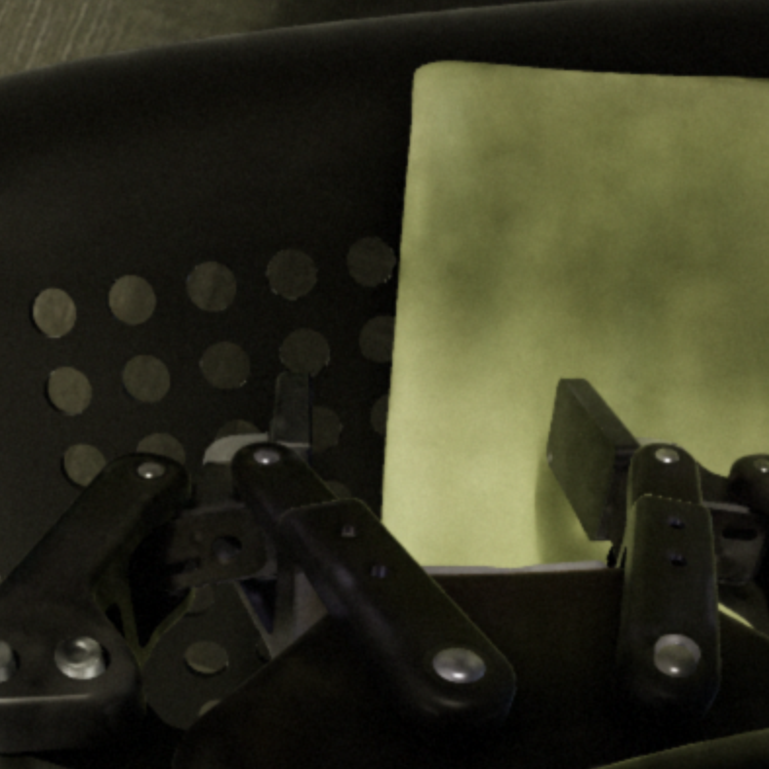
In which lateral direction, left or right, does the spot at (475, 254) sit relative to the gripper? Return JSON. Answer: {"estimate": "right"}
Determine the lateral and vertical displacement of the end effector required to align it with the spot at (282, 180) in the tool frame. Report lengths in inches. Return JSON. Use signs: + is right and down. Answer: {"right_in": -1.4, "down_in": -1.8}
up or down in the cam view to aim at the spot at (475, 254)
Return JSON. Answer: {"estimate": "up"}
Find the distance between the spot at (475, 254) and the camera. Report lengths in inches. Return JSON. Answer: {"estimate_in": 7.4}
